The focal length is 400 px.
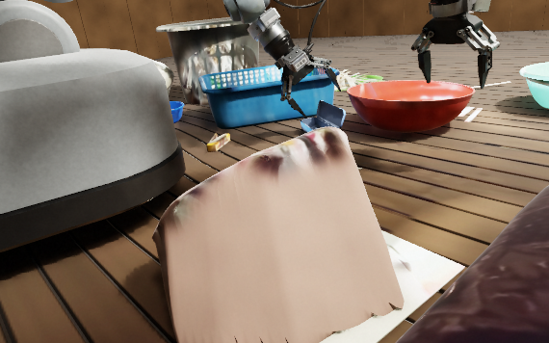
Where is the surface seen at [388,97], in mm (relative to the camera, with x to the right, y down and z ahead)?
(317, -204, 1114)

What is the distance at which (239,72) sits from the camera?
135.2 cm

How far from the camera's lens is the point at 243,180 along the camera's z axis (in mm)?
453

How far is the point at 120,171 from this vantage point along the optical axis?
567mm

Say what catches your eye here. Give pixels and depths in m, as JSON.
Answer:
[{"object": "red bowl", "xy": [423, 115], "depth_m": 0.870}]

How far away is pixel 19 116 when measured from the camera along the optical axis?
482 millimetres

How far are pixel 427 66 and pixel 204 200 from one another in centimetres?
52.1

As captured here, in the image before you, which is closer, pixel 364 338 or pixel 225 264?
pixel 364 338

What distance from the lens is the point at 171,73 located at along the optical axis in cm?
149.5

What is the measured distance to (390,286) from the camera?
0.42 m

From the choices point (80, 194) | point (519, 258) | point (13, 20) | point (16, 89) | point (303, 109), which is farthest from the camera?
point (303, 109)

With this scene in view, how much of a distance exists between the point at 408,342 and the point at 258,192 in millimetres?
216

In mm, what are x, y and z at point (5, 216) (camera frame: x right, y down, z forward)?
(-341, 57, 499)

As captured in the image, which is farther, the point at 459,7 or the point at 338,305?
the point at 459,7

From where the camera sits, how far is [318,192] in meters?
0.46

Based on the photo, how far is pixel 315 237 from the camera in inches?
17.04

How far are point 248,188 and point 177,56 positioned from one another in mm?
1150

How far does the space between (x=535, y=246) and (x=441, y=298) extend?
101mm
